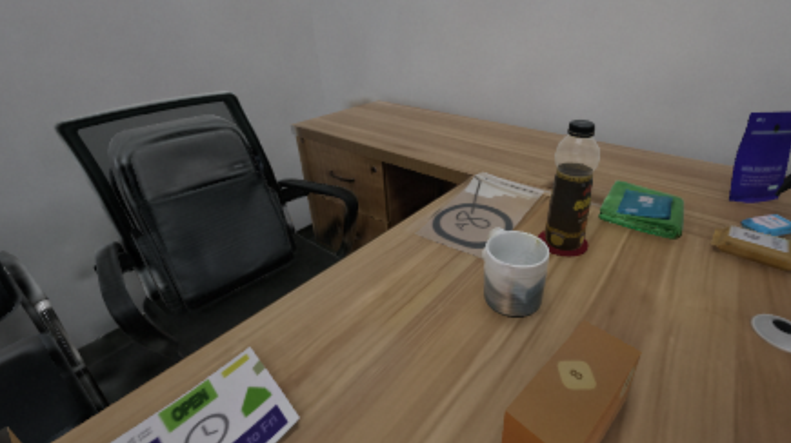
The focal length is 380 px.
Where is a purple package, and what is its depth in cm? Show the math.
Position in the image: (773, 138)
Endpoints: (750, 203), (774, 112)
Apparent span = sqrt((774 - 750)^2 + (203 - 112)^2) = 94 px
Physical span: about 20.0 cm
Distance from the camera = focal length * physical span / apparent span = 380 * 20.0 / 94 = 80.9 cm
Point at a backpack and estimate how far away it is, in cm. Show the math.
Position in the image: (177, 184)
Endpoints: (160, 123), (238, 288)
Apparent span = sqrt((238 - 160)^2 + (288 - 123)^2) = 183 px
Physical span: about 48.3 cm
Distance from the camera = focal length * physical span / apparent span = 380 * 48.3 / 183 = 100.3 cm
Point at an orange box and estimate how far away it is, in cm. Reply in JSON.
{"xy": [535, 438], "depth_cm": 32.8}
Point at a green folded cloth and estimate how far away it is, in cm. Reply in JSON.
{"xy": [611, 200], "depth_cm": 81.2}
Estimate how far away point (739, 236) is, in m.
0.68
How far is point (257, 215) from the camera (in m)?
1.12
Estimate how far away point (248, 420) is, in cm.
41.2
